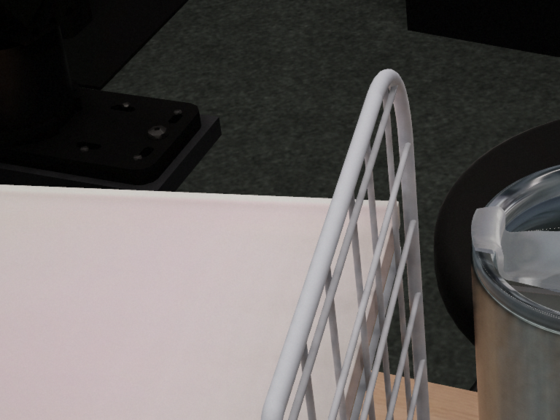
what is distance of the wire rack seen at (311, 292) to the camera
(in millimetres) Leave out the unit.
294
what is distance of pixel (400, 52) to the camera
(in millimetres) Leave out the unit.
2240
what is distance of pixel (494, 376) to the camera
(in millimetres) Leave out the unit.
462
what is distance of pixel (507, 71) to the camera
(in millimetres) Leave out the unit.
2160
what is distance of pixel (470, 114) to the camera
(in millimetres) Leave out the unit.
2074
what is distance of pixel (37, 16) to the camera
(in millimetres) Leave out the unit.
781
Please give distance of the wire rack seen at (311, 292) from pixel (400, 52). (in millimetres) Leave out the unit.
1970
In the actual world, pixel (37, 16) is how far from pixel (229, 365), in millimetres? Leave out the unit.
456
